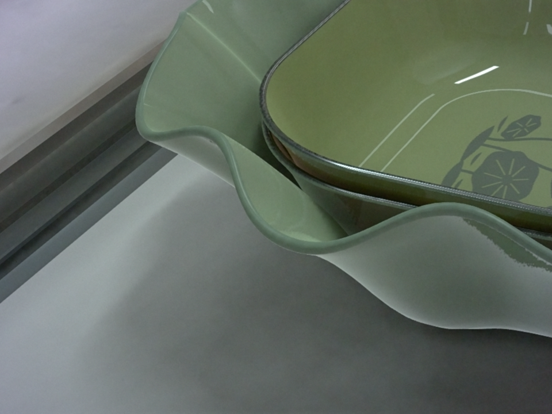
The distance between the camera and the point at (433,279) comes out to seventeen inches.
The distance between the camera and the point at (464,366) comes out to eighteen inches.
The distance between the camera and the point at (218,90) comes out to nineteen inches.
